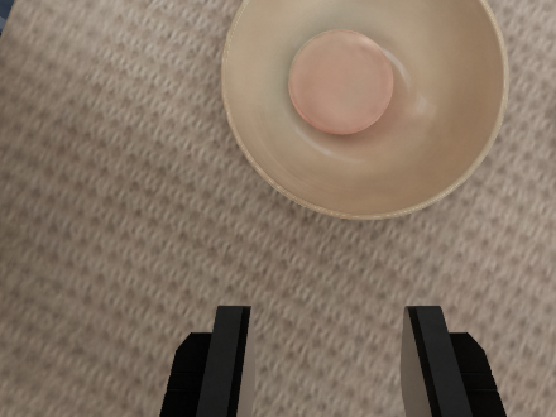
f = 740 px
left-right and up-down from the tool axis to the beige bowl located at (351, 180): right: 0.016 m / down: 0.062 m
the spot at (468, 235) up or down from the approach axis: down
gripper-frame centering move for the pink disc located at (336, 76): right: 0.010 m / down: 0.023 m
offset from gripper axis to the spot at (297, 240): left: 0.008 m / down: 0.095 m
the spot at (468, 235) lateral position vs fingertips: right: 0.072 m
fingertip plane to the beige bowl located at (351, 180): 0.179 m
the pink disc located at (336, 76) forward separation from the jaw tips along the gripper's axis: 0.207 m
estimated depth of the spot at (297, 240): 0.350 m
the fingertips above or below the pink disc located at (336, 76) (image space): below
